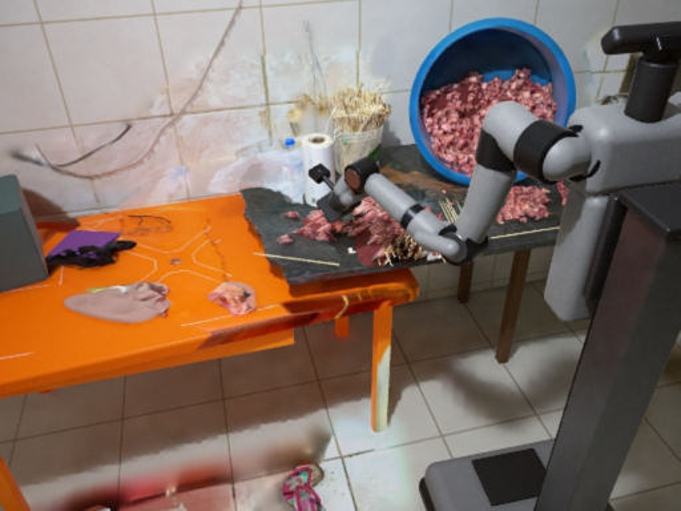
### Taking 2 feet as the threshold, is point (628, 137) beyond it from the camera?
Yes.

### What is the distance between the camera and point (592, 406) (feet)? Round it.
Around 4 feet.

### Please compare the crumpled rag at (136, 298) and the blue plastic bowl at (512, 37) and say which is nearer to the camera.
The crumpled rag.

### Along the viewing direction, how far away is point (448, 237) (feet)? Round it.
Around 4 feet.

